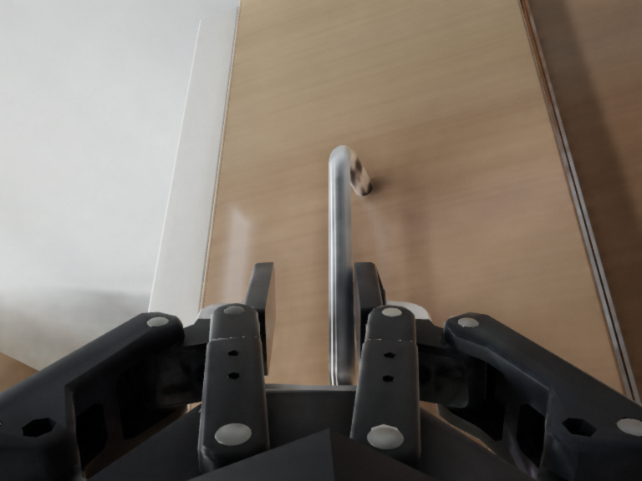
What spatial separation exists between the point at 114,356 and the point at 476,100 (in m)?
0.183

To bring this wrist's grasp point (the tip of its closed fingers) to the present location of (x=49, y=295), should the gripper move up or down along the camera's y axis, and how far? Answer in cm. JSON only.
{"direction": "down", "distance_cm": 5.7}

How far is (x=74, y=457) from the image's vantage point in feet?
0.378

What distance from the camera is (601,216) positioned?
0.811 ft

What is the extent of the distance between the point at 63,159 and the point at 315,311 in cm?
46.7

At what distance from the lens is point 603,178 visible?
0.839 feet

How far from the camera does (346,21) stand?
0.321 m

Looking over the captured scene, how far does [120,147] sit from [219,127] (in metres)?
0.298

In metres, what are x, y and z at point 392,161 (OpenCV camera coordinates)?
(0.029, -0.033, 0.259)

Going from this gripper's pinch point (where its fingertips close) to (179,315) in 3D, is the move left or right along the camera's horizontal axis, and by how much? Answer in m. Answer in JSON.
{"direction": "left", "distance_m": 0.061}

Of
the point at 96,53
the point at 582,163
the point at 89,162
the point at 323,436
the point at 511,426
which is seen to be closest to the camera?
the point at 323,436

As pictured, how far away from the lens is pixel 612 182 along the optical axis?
9.97 inches

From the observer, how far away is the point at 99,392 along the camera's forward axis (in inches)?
5.29

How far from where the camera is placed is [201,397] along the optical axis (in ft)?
0.518

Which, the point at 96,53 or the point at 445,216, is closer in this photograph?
the point at 445,216

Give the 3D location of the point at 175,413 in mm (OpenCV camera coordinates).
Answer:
(-36, 43, 157)

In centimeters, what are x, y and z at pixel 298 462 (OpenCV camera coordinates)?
(-0.2, 2.5, 7.1)

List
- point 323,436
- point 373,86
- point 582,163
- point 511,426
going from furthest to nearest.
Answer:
1. point 373,86
2. point 582,163
3. point 511,426
4. point 323,436

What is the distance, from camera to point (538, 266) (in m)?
0.210

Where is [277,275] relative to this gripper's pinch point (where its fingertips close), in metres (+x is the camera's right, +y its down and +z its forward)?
(-0.016, -0.002, 0.044)

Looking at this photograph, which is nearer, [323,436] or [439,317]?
[323,436]

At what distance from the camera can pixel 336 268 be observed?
201mm

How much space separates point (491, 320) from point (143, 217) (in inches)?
23.15

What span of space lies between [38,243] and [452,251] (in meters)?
0.637

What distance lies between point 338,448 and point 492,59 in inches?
9.13

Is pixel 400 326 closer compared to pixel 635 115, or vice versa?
pixel 400 326

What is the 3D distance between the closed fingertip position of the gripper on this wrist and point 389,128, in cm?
9.6
